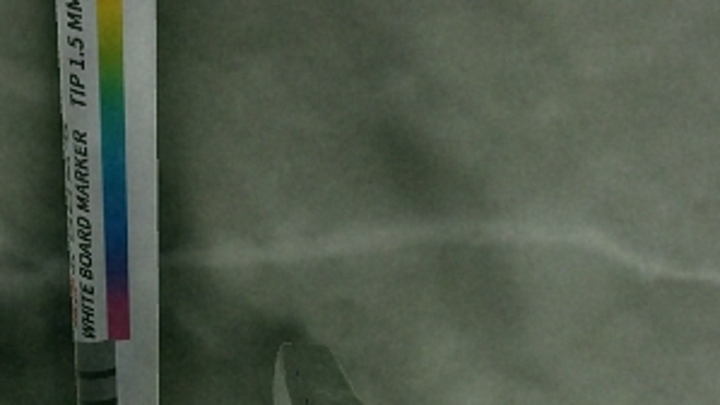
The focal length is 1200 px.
**Question:** i need the depth for the white whiteboard marker near <124, 150>
1. 39 mm 2. 71 mm 3. 129 mm
**Answer:** 3

**Question:** Could you work out the distance between the white whiteboard marker near <124, 150> and pixel <518, 251>?
1. 24 mm 2. 11 mm 3. 114 mm 4. 52 mm
**Answer:** 4

**Question:** For this image, determine the depth of pixel <280, 261>.
1. 149 mm 2. 211 mm
**Answer:** 1

**Question:** how far between pixel <441, 239> and pixel <258, 259>
1. 52 mm 2. 80 mm 3. 35 mm 4. 23 mm
**Answer:** 4

**Question:** Camera distance of pixel <176, 182>?
1. 74 mm 2. 143 mm 3. 276 mm 4. 38 mm
**Answer:** 2

